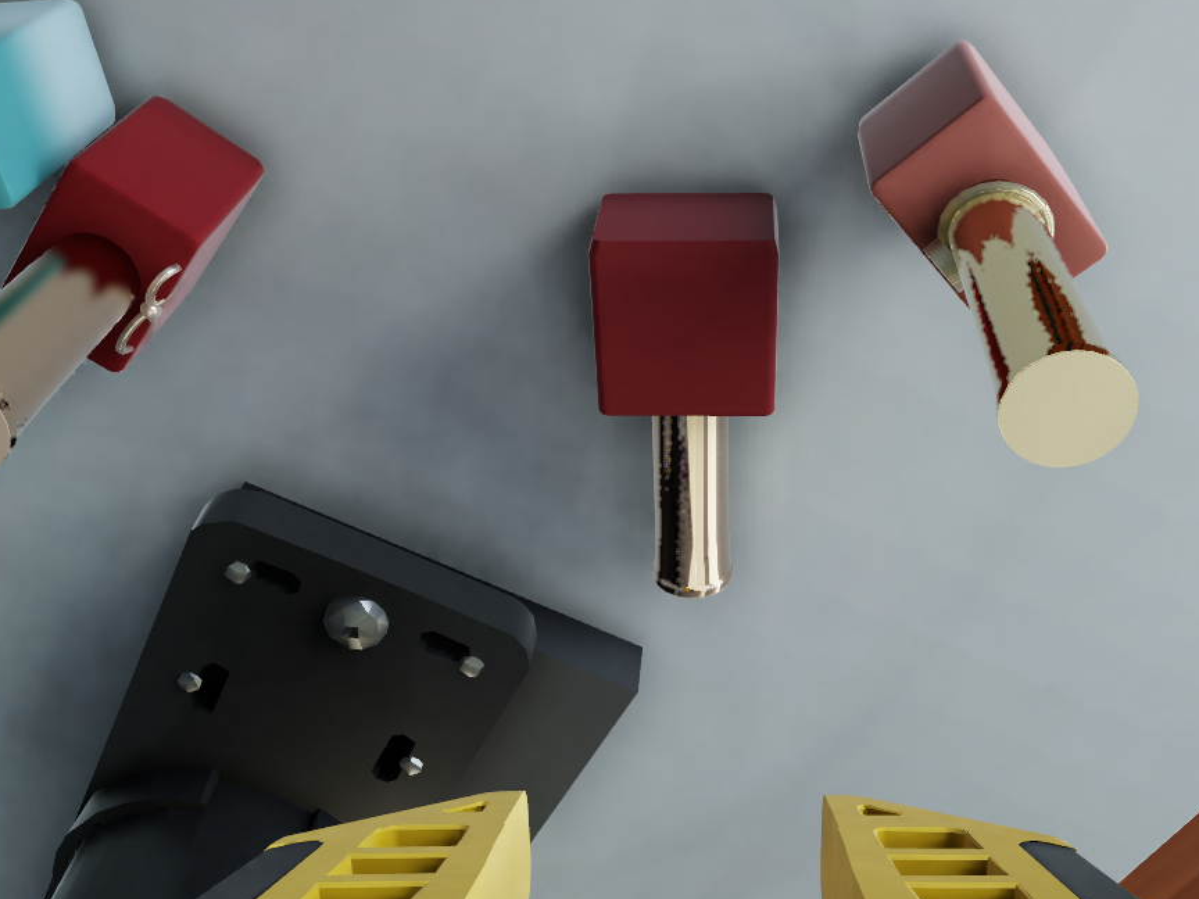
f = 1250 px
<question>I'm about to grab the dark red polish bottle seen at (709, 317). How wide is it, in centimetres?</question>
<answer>3.0</answer>
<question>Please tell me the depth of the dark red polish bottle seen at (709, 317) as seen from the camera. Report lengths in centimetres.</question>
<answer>20.5</answer>
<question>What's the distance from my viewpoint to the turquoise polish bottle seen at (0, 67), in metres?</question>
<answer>0.177</answer>
